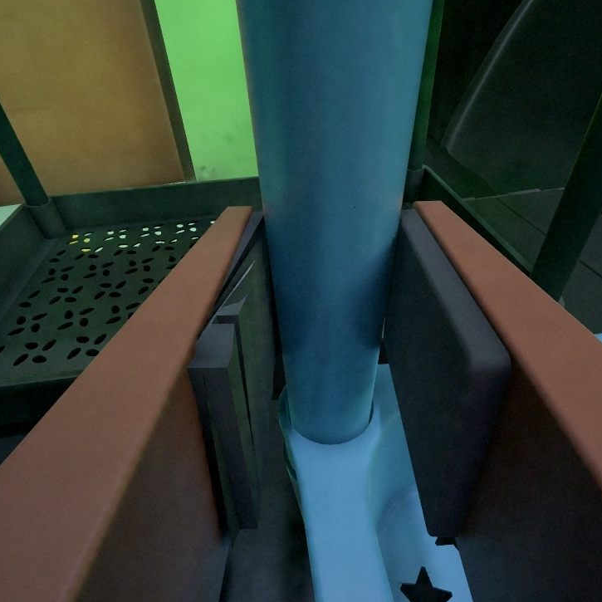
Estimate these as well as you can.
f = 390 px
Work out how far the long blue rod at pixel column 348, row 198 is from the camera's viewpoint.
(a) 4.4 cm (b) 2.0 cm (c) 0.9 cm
a
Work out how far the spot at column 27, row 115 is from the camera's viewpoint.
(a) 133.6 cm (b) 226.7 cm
a
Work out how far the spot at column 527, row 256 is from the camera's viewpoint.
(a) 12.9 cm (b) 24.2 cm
b
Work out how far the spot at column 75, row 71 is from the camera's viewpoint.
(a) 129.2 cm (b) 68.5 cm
a
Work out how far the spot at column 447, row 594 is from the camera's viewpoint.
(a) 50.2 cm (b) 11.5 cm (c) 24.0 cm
b
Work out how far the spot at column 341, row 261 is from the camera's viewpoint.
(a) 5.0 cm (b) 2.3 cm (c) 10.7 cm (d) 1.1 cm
a
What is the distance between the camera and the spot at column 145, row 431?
2.4 cm
